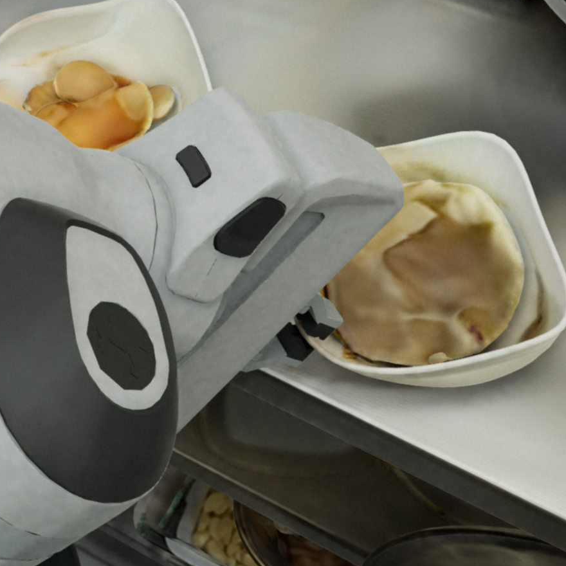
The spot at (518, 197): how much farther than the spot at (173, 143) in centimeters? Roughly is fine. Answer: 17 cm
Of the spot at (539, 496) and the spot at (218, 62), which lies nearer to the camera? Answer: The spot at (539, 496)
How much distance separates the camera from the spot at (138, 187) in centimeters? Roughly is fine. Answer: 49 cm
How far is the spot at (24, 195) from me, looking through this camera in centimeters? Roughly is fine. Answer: 43 cm
